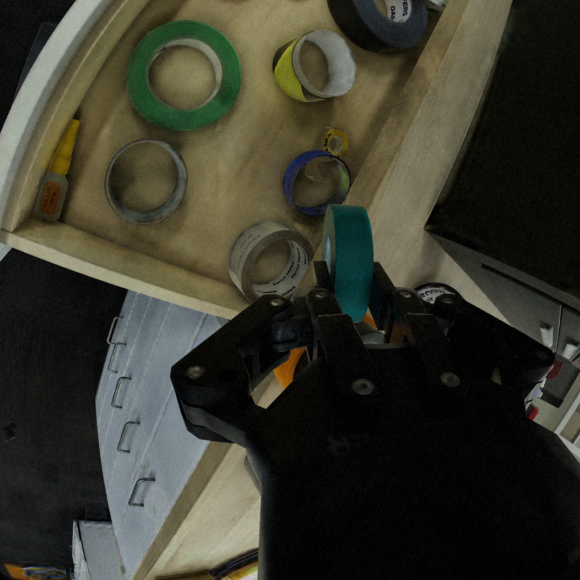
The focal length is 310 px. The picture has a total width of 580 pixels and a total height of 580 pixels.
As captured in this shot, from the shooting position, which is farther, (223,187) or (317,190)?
(317,190)

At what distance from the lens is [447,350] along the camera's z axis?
0.086m

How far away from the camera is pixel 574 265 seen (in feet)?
0.585

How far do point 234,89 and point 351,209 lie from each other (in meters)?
0.209

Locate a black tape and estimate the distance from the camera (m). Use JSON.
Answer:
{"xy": [367, 30], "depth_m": 0.279}

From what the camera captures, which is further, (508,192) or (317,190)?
(317,190)

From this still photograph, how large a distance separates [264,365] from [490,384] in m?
0.083

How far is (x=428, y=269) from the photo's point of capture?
348mm

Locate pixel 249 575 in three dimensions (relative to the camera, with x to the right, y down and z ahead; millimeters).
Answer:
(-95, 671, 504)

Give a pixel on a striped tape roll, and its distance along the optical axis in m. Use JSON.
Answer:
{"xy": [289, 62], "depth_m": 0.263}

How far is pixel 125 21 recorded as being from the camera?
17.7 centimetres

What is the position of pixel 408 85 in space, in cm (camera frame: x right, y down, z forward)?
(12.2, -20.8, 25.3)

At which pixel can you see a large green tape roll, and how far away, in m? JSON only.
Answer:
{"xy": [180, 30], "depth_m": 0.210}

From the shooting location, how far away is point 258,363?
112 mm

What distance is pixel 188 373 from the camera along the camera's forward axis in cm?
8.4

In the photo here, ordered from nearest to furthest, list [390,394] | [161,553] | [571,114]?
[390,394], [571,114], [161,553]

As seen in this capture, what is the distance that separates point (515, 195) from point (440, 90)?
12.9 centimetres

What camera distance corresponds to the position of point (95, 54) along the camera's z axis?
0.545 ft

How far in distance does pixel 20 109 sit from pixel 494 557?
283 mm

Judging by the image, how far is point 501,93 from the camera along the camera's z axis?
250 millimetres
